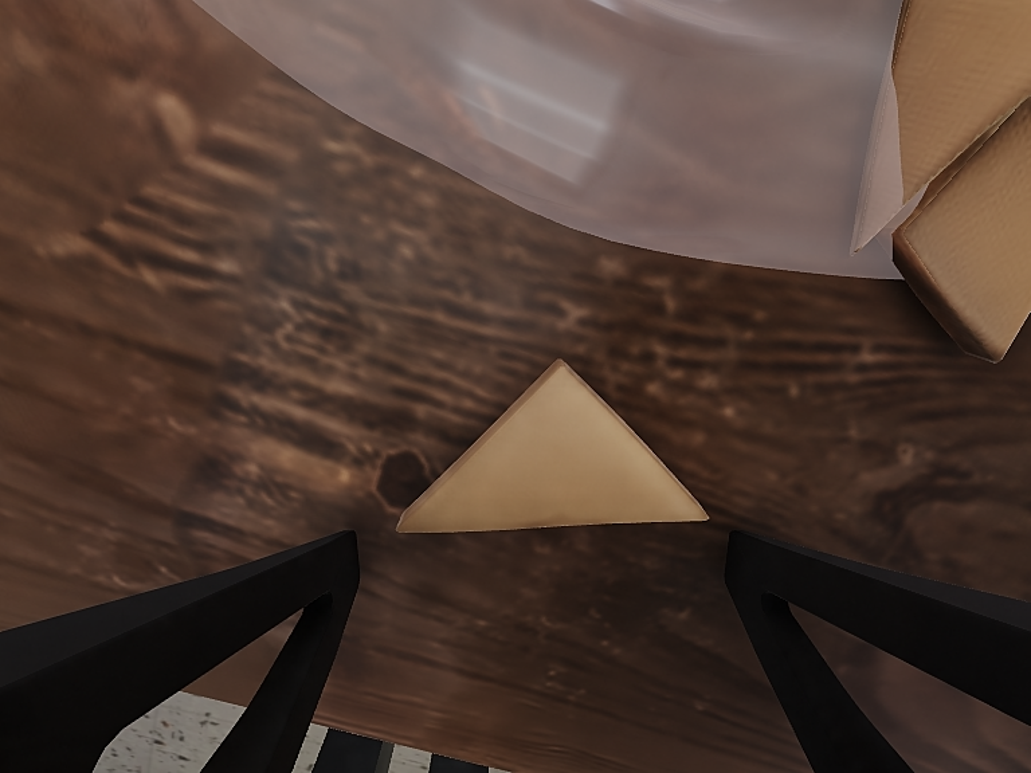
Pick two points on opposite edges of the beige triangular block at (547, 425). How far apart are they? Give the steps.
Physical span ≈ 3.2 cm
Edges: (545, 370), (552, 527)
Span in the image = √((552 − 545)² + (527 − 370)²) = 157 px
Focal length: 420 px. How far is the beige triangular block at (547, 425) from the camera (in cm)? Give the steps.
Depth = focal length × physical span / span in the image = 420 × 3.2 / 157 = 8.6 cm
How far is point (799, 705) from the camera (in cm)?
7.6
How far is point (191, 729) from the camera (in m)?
1.199
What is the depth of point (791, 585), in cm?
7.8
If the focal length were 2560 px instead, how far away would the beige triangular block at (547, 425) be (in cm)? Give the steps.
Depth = focal length × physical span / span in the image = 2560 × 3.2 / 157 = 52.2 cm
